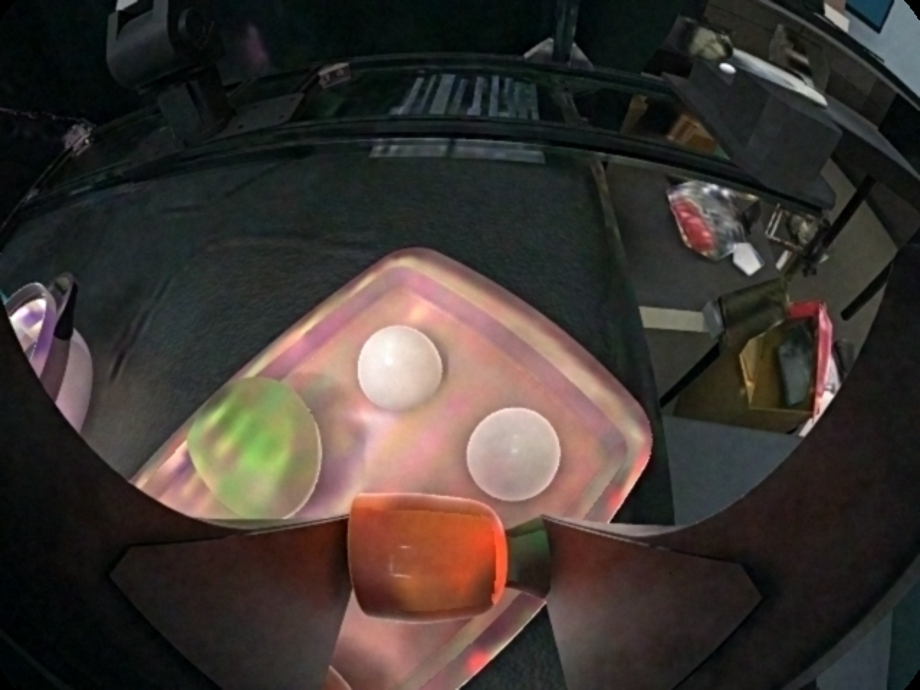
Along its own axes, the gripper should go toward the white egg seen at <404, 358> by 16 mm to the left and 35 mm up.
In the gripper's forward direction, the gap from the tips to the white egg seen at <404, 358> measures 50 mm.
